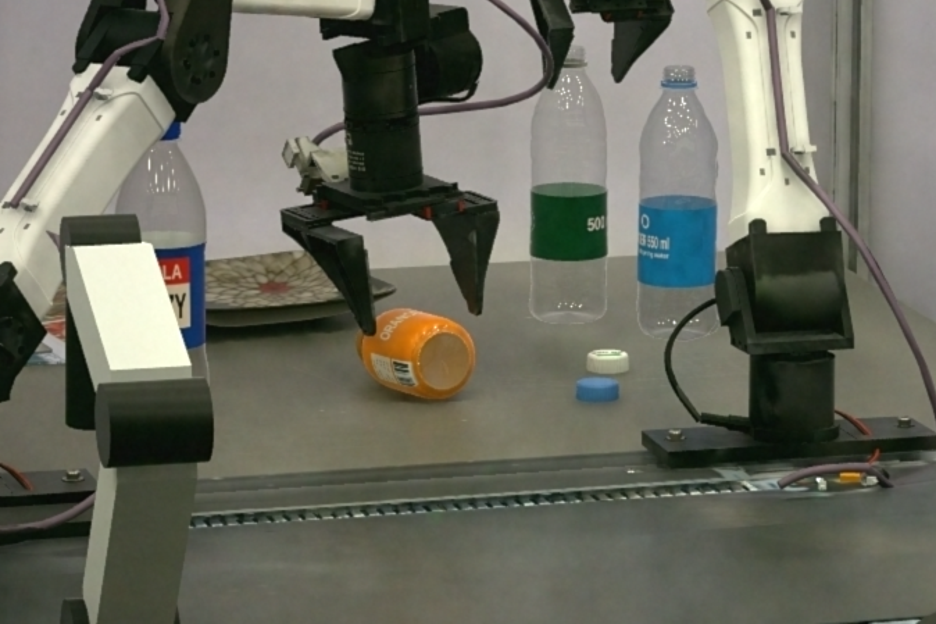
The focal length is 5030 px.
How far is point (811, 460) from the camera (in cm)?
363.6
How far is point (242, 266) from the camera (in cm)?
420.3
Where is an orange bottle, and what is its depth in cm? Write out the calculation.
Location: (407, 362)
Endpoints: (407, 393), (428, 314)
Span in the image = √((428 - 407)² + (393 - 314)²) = 82 px
Real span ≈ 6.2 cm
Distance = focal length × real span / span in the image = 5030 × 6.2 / 82 = 380.3 cm
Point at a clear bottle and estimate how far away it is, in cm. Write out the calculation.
Location: (558, 200)
Endpoints: (530, 184), (606, 184)
Span in the image = 606 - 530 = 76 px
Real span ≈ 6.2 cm
Distance = focal length × real span / span in the image = 5030 × 6.2 / 76 = 410.3 cm
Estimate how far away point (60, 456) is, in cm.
362.8
